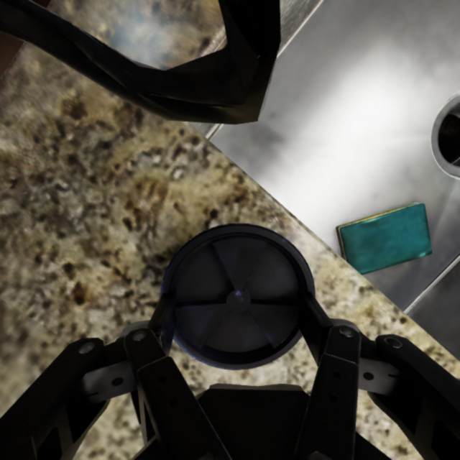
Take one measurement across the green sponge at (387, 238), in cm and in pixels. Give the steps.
Physical size ≈ 12.1 cm
Endpoints: (341, 253), (428, 226)
Apparent size = √((428 - 341)² + (253 - 226)²) = 91 px
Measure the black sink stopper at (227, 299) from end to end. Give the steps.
Physical size ≈ 8.3 cm
Endpoints: (175, 317), (311, 272)
Apparent size = √((311 - 175)² + (317 - 272)²) = 143 px
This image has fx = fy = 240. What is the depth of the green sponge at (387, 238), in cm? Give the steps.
Distance = focal length · physical size / apparent size = 240 · 12.1 / 91 = 31.9 cm
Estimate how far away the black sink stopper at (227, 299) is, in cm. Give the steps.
Distance = focal length · physical size / apparent size = 240 · 8.3 / 143 = 13.9 cm
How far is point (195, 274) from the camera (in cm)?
14.2
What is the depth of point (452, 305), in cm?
31.3
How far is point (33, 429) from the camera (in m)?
0.063
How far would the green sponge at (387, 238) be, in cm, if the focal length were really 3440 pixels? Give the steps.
Distance = focal length · physical size / apparent size = 3440 · 12.1 / 91 = 457.4 cm
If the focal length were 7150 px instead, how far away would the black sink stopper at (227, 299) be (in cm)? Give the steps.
Distance = focal length · physical size / apparent size = 7150 · 8.3 / 143 = 415.0 cm
